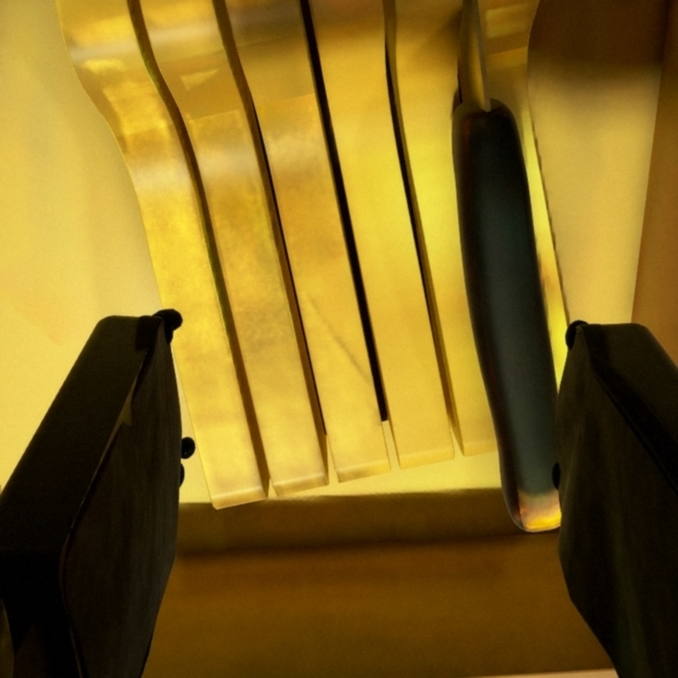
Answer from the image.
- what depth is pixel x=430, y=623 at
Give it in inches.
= 12.0
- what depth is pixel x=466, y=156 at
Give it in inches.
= 9.2
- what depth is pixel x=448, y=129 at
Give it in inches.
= 10.5
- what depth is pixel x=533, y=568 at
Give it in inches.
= 13.2
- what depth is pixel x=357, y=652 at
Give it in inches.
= 11.5
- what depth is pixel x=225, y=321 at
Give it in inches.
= 10.9
